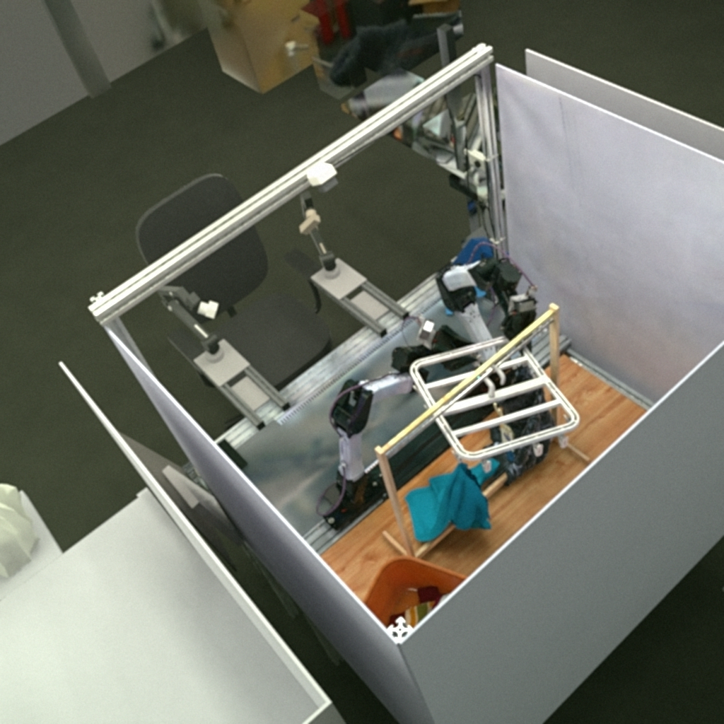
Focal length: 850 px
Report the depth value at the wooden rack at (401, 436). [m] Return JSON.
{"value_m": 2.02}
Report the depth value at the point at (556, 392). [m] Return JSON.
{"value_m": 2.21}
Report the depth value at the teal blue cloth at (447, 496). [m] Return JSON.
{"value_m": 2.24}
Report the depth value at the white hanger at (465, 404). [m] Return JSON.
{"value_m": 2.19}
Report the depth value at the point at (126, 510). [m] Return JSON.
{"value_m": 2.79}
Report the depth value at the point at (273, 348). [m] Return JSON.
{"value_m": 3.50}
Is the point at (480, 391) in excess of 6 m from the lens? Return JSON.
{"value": false}
